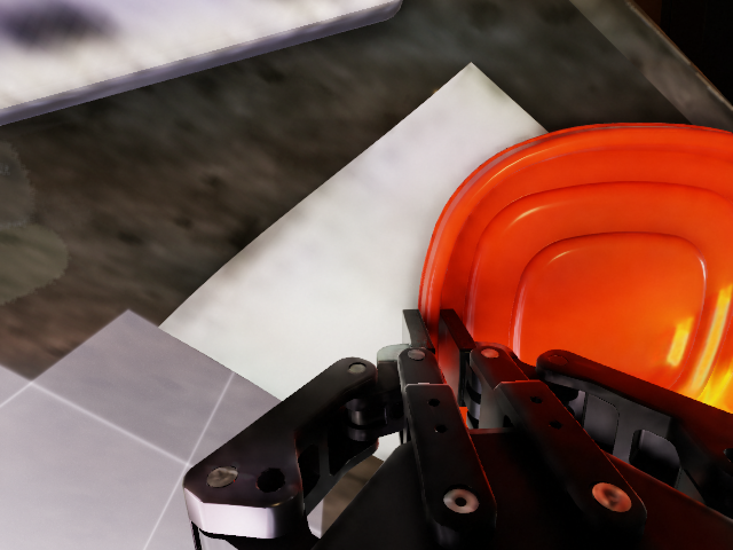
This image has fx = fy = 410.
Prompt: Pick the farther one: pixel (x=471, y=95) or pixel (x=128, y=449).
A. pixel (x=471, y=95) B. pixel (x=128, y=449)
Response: B

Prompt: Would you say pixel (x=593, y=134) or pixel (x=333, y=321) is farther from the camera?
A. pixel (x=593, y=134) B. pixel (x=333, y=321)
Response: B

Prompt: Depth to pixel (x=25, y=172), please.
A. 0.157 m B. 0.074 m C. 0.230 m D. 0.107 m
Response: A

